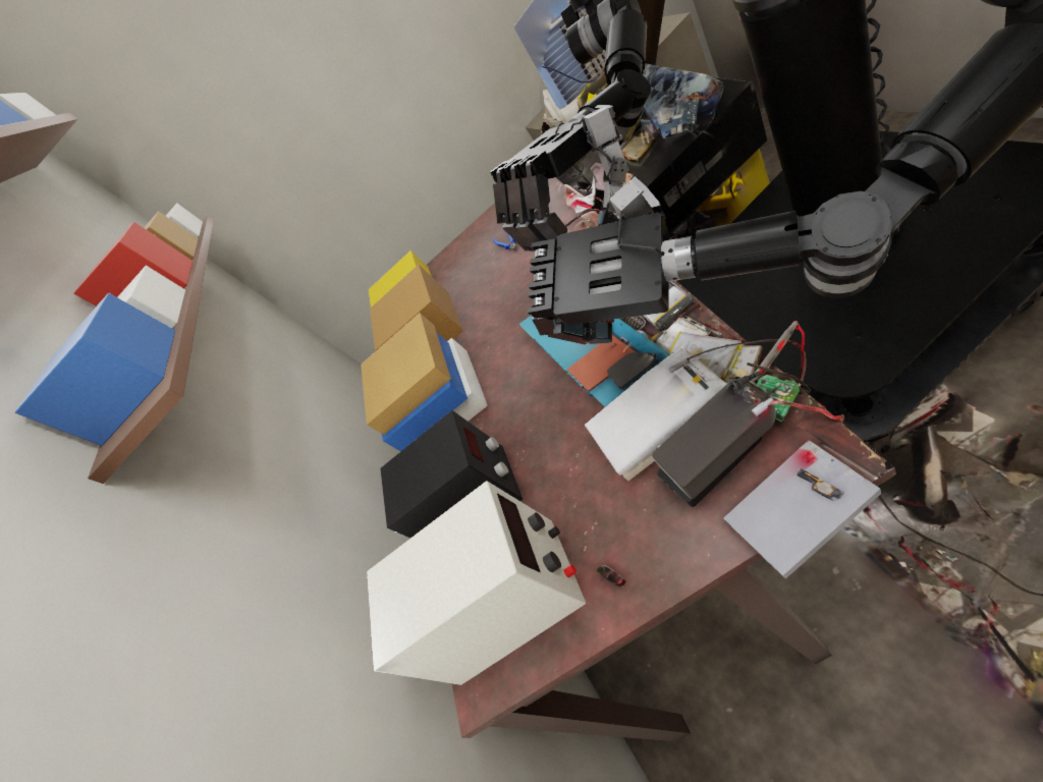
**The length of the dark grey box at pixel <703, 450> is what?**
~16.2 centimetres

**In the real world, how wide is the dark grey box at pixel <703, 450>?**
~8.1 centimetres

**How long do you think the light grey box at pixel <771, 525> is?**
~13.1 centimetres

**Distance of the light grey box at pixel <771, 525> from the lens?**
~52.5 centimetres

**What's the length of the vector from the orange rectangular plate at pixel <603, 354> to the tan box at pixel <386, 394>?**
~40.0 centimetres

**How long would a straight line from the dark grey box at pixel <703, 450> to the light grey box at pixel <771, 525> be?**
~10.4 centimetres

**How far away does the tan box at pixel <386, 394> sit from the point where this was shot?**
~88.9 centimetres

